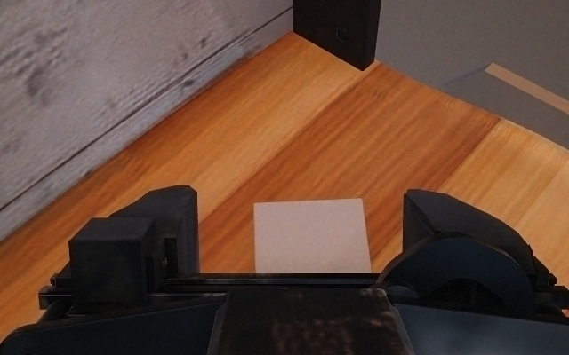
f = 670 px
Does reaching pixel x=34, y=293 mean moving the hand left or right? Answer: left
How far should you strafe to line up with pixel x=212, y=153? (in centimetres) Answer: left 3.3 cm
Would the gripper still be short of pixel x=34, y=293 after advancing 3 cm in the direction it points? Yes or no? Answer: yes
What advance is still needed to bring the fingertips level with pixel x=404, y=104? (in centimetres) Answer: approx. 12.0 cm
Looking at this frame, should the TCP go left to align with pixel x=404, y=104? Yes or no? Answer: no
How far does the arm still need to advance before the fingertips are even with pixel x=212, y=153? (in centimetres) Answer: approx. 10.1 cm
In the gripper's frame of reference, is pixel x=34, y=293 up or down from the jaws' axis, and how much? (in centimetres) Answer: down 4.2 cm
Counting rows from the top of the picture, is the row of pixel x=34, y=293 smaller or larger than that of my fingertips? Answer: larger
